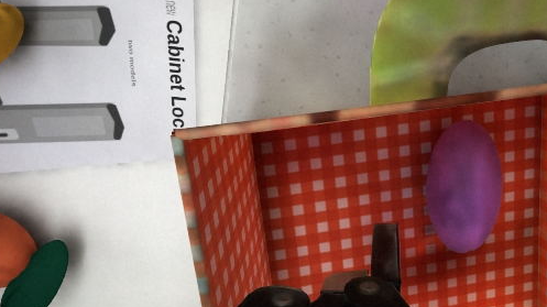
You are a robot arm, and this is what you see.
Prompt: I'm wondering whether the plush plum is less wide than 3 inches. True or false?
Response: True.

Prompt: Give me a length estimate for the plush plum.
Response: It's about 2.2 inches long.

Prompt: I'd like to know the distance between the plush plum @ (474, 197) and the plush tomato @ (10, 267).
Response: It's about 12.5 inches.

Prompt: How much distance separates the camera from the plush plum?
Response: Around 8.7 inches.

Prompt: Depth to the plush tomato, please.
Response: The depth is 14.5 inches.

